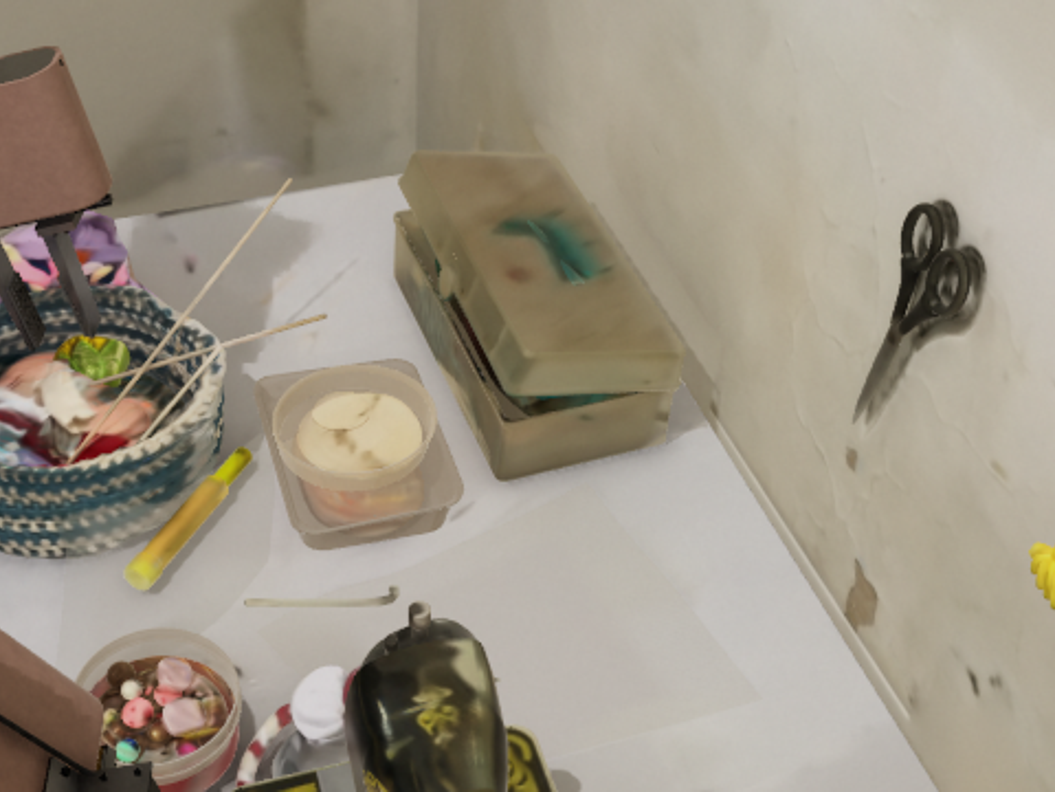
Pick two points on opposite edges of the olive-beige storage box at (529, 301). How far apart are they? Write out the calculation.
Actual span ~ 16.8 cm
Edges: (432, 351), (622, 255)
Span in pixels = sqrt((622 - 432)**2 + (351 - 255)**2) = 213 px
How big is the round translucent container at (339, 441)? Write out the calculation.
Actual span ~ 11.7 cm
Edges: (272, 427), (434, 427)
Span in pixels = 434 - 272 = 162 px
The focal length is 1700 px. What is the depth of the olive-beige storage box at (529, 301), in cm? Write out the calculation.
Distance from the camera = focal length * actual span / span in pixels = 1700 * 16.8 / 213 = 134.1 cm
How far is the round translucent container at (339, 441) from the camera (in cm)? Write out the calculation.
Distance from the camera = focal length * actual span / span in pixels = 1700 * 11.7 / 162 = 122.8 cm
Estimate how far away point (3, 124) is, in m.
1.064
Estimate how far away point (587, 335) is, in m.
1.211
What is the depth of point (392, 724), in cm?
76.4
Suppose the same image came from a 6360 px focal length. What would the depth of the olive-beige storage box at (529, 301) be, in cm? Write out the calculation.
Distance from the camera = focal length * actual span / span in pixels = 6360 * 16.8 / 213 = 501.6 cm
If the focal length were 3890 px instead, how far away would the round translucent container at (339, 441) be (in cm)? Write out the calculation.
Distance from the camera = focal length * actual span / span in pixels = 3890 * 11.7 / 162 = 280.9 cm
